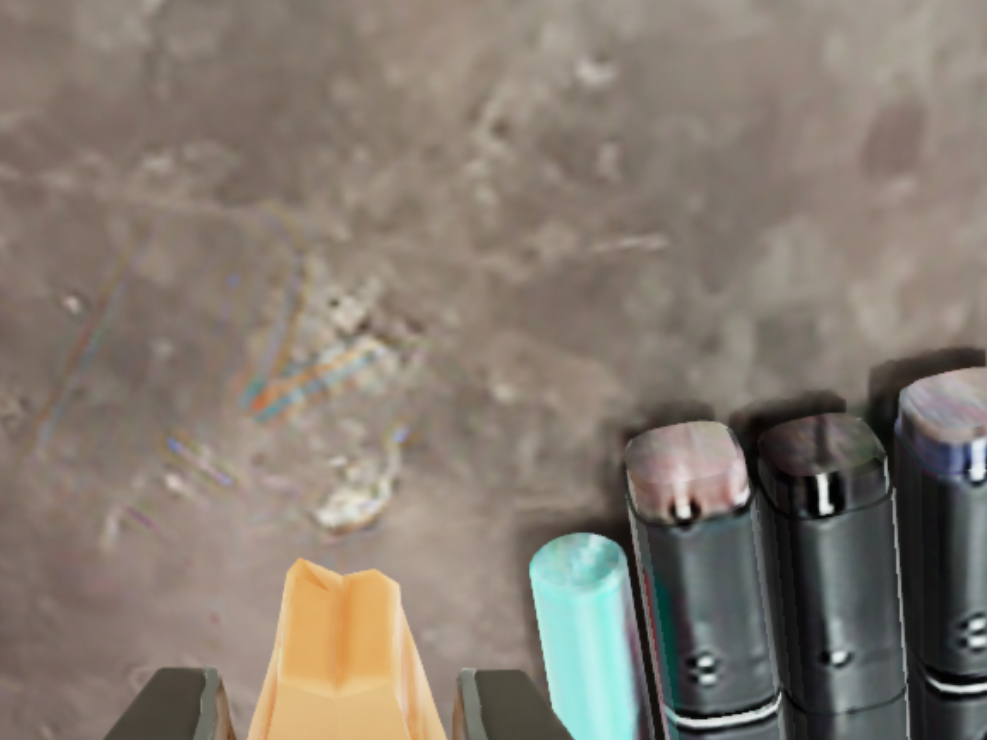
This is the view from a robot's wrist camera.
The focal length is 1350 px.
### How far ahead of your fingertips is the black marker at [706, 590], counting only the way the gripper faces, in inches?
2.0 in forward.

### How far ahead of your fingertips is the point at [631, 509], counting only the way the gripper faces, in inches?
2.2 in forward.

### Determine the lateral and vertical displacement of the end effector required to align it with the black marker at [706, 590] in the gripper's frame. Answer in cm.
To line the gripper up with the black marker at [706, 590] in its own frame, it should move 4.2 cm to the right and 2.8 cm down.

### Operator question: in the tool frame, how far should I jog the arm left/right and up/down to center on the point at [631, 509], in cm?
The sideways and vertical offset from the gripper's axis to the point at [631, 509] is 3.3 cm to the right and 2.0 cm down.

